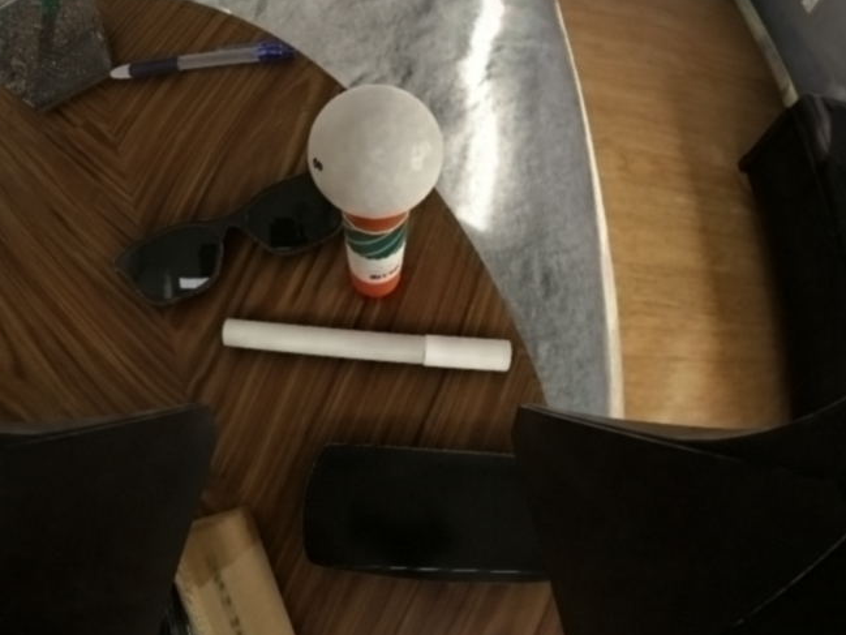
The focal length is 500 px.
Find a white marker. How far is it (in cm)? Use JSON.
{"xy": [344, 343], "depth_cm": 24.3}
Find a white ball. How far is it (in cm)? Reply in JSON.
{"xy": [364, 166], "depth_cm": 13.3}
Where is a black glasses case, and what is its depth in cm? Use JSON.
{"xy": [403, 539], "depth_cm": 19.9}
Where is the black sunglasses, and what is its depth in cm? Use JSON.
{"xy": [292, 228], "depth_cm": 26.0}
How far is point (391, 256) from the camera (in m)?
0.210
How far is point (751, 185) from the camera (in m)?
1.361
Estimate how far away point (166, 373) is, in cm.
25.2
